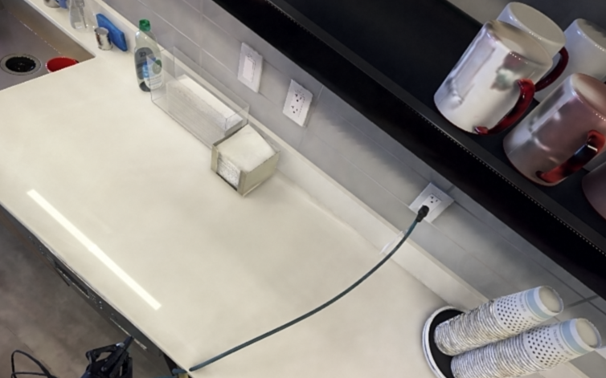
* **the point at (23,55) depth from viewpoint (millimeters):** 1384
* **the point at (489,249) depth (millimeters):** 834
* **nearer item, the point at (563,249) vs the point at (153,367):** point at (563,249)
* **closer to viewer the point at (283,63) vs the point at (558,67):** point at (558,67)
